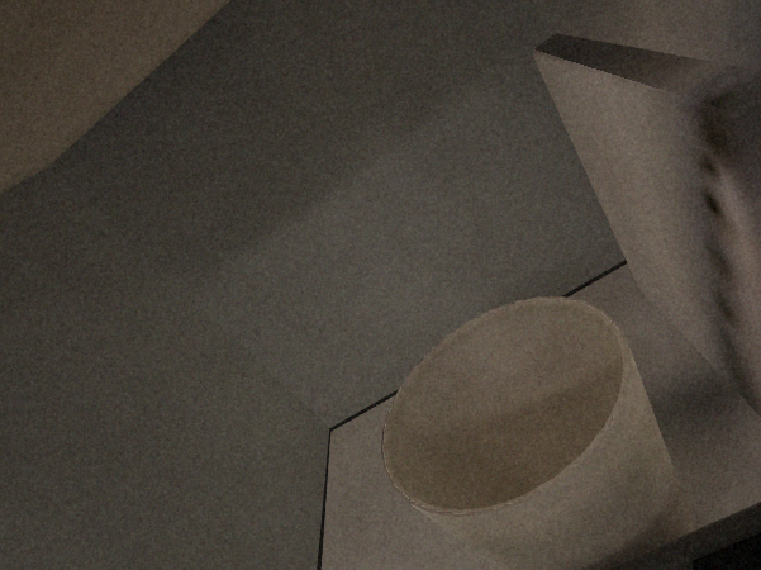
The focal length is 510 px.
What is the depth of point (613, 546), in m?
0.436
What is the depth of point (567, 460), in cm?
68.2
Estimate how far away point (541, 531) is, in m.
0.403
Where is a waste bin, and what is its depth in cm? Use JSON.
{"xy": [552, 470], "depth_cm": 68.8}
